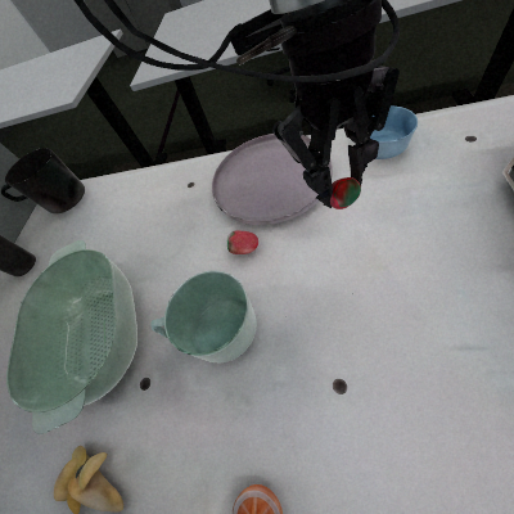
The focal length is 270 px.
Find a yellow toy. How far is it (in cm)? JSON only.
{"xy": [76, 491], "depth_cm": 34.2}
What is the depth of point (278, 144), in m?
0.646
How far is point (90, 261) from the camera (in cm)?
51.0
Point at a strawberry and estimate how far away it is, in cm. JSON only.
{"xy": [342, 194], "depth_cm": 33.8}
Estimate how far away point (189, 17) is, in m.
1.338
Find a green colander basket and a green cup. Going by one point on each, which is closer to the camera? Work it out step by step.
Green colander basket: pixel (91, 337), depth ≈ 49.4 cm
Green cup: pixel (220, 332), depth ≈ 43.8 cm
Depths: 43.8 < 49.4
Closer to the camera: green cup
